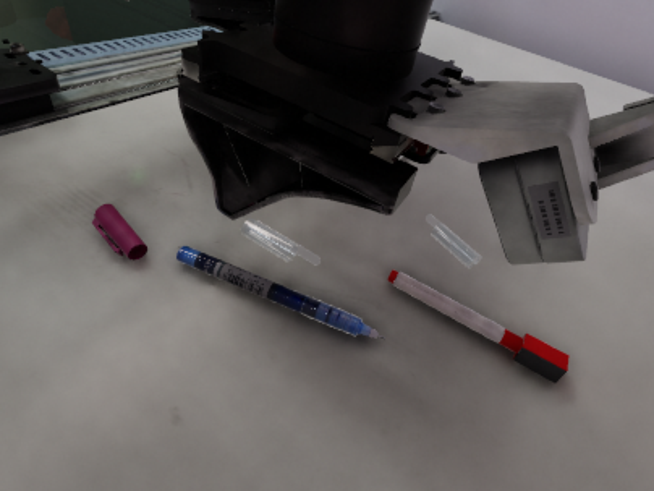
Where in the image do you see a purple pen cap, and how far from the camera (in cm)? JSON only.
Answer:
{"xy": [123, 232], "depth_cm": 22.7}

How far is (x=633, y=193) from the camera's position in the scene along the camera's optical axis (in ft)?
1.210

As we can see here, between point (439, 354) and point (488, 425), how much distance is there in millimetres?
39

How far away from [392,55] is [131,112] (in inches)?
11.51

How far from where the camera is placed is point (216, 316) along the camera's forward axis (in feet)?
0.691

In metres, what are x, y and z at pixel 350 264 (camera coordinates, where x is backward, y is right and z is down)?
(-0.249, 0.017, 0.009)

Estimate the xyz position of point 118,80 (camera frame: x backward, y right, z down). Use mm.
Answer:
(-375, -200, -165)

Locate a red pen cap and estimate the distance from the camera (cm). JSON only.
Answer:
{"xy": [546, 365], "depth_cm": 20.3}

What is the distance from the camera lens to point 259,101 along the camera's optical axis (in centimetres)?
14.0

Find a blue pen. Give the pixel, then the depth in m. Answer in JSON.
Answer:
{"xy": [227, 274], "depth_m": 0.220}

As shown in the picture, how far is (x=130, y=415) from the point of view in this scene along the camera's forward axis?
0.571ft

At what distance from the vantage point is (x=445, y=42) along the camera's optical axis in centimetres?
67.3

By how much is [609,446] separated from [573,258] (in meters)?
0.135

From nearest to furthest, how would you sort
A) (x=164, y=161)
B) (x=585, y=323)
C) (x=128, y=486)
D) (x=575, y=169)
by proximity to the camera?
(x=575, y=169)
(x=128, y=486)
(x=585, y=323)
(x=164, y=161)

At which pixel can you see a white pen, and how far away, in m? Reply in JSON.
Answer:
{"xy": [489, 326], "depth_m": 0.215}

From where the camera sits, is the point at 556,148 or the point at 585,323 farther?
the point at 585,323

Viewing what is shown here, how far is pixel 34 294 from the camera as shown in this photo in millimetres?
207

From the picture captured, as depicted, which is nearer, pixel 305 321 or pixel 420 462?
pixel 420 462

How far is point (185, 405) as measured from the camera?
179 millimetres

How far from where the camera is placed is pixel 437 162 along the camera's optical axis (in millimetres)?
355
